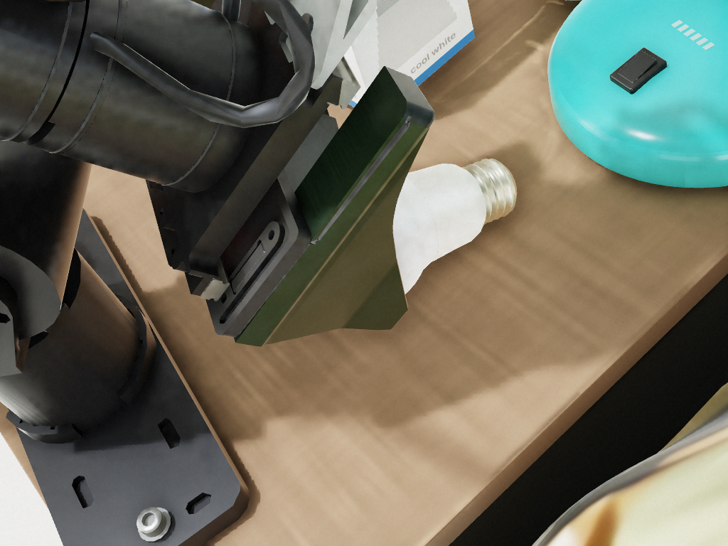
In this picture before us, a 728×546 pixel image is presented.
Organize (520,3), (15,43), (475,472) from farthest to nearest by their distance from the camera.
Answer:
(520,3) > (475,472) > (15,43)

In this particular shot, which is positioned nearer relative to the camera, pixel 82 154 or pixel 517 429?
pixel 82 154

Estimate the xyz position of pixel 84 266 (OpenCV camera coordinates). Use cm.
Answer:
(-10.8, -0.3, 35.7)

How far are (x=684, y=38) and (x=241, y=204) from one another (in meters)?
0.222

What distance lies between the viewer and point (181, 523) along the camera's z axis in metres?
0.344

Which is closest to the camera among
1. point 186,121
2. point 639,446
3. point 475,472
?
point 186,121

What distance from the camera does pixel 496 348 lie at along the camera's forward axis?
0.365m

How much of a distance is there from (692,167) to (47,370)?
0.869ft

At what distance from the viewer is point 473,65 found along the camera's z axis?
463mm

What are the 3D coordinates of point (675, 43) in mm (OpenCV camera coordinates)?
(133, -98, 395)

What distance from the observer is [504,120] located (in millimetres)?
435

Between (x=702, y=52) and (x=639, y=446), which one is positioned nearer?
(x=702, y=52)

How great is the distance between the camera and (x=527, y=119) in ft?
1.417

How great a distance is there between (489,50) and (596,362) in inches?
7.41

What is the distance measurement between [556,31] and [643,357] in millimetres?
177

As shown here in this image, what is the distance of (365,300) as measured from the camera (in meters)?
0.339

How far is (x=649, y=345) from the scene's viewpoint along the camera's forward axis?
1.186 feet

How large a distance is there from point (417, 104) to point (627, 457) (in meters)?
0.245

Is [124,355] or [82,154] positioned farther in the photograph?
[124,355]

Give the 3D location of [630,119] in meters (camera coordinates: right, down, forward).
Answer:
(0.110, -0.064, 0.383)

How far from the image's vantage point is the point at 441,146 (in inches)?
17.18

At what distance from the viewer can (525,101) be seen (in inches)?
17.29

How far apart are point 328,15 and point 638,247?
183 mm
